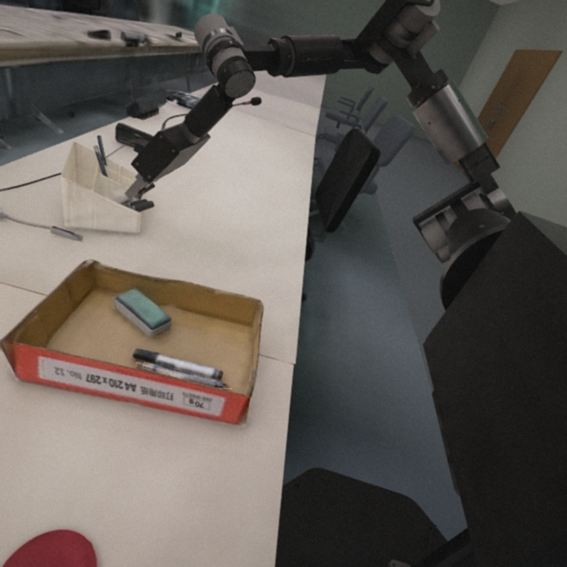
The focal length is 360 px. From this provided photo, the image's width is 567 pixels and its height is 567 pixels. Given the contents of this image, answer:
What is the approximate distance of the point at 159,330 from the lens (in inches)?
24.95

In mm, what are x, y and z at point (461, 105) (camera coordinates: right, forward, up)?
(327, 666, 327)

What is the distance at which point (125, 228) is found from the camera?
0.864 meters

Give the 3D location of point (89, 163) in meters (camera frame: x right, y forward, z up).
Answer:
(-0.511, 0.953, 0.317)

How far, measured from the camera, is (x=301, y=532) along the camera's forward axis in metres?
0.869

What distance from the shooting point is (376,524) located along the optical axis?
93.4 cm

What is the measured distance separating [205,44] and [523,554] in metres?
0.729

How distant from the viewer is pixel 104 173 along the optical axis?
0.906m

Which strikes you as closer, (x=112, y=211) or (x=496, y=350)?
(x=496, y=350)

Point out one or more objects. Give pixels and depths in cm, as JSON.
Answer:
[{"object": "green board eraser", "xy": [141, 304], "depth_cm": 64.5}, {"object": "cardboard tray", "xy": [94, 340], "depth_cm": 59.4}, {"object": "pen", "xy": [221, 385], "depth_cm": 58.3}, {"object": "beige box", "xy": [81, 177], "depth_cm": 96.8}, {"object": "whiteboard marker", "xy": [135, 354], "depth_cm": 57.8}]

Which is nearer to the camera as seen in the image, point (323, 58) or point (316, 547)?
point (323, 58)

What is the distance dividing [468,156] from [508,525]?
61.2cm

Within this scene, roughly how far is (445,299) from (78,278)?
0.619 m

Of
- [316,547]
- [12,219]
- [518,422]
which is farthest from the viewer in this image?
[316,547]

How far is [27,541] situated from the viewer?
0.373 metres

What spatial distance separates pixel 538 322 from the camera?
0.371 meters

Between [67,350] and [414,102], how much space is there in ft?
2.475

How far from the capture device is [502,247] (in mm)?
475
